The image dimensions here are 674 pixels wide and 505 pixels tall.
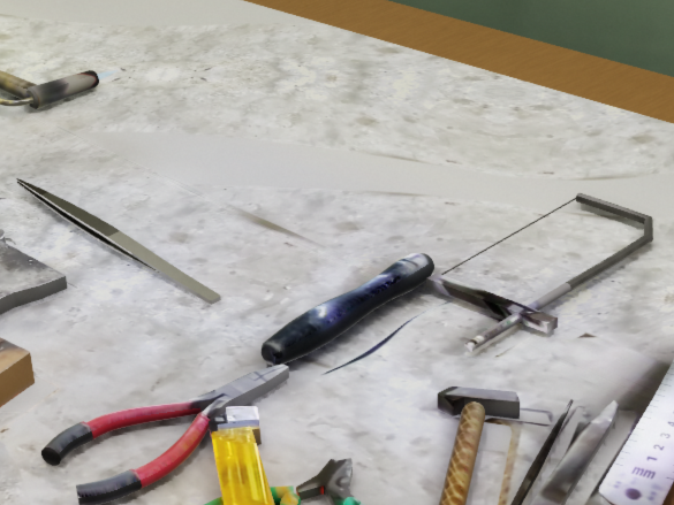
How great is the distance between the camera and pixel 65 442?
2.651 feet

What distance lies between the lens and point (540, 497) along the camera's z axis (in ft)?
2.523

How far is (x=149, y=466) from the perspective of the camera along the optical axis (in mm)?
790

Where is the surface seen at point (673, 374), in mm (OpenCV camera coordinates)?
(166, 60, 847)

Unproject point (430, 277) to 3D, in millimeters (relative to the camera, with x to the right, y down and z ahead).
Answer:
(51, 14, 928)

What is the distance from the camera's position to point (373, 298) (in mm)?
902

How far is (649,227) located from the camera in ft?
3.171

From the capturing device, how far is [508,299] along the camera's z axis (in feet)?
2.973

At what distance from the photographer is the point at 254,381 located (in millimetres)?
849

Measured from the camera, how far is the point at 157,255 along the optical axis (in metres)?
0.965

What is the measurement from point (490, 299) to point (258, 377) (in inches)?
5.43
